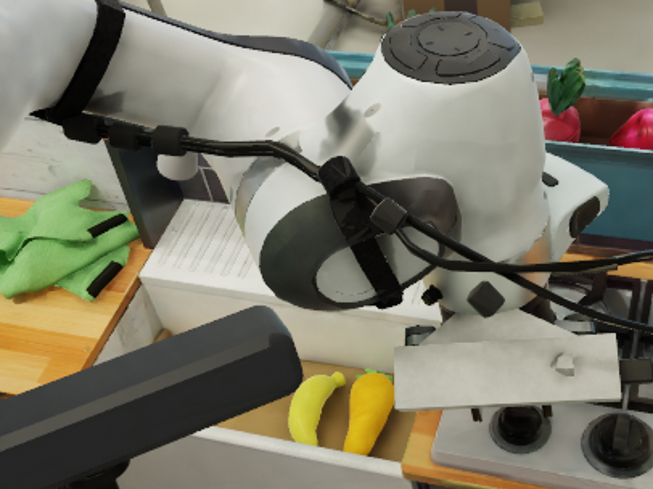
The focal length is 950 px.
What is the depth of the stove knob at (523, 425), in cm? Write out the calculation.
Real size ≈ 3.7 cm
Edges: (497, 425), (543, 425)
Size in the image = 543 − 497 = 46 px
Distance from the camera = focal length × real size ÷ size in the image = 950 × 3.7 ÷ 46 = 76.4 cm
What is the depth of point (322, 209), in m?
0.476
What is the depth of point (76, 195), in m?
1.002
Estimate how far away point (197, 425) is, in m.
0.361
